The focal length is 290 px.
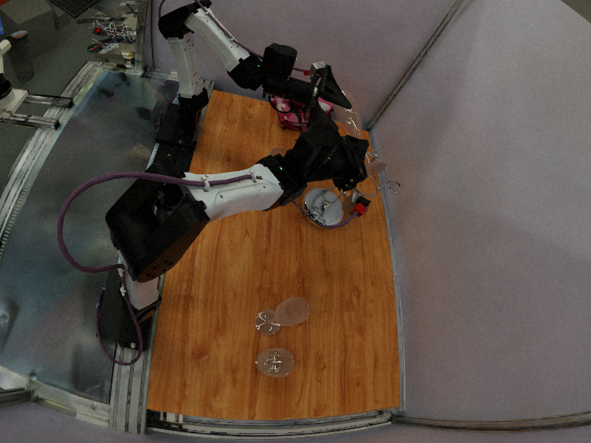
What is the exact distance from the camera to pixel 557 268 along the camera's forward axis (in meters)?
0.425

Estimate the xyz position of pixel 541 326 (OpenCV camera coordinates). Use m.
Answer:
(0.526, 0.231, 0.432)

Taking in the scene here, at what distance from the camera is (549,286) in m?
0.435

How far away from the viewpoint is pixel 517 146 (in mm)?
551

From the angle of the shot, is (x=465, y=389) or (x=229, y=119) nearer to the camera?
(x=465, y=389)

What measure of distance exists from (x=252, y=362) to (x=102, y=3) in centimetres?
109.8

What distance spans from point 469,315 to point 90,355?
94.1 cm

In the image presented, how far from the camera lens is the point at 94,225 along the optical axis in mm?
644

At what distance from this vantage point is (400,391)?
2.511 ft

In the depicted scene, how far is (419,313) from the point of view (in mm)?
817

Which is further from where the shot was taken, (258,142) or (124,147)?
(258,142)

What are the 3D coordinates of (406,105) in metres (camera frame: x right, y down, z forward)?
(0.448, -0.448, 1.023)

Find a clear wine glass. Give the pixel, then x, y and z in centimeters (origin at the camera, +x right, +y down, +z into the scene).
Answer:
(279, 364), at (-3.3, 34.6, 63.9)

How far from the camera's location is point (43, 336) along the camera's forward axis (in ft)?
1.545

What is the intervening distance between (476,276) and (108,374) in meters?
0.931

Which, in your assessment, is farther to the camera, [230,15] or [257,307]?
[230,15]

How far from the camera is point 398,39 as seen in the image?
868 mm

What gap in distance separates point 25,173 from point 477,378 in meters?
1.405
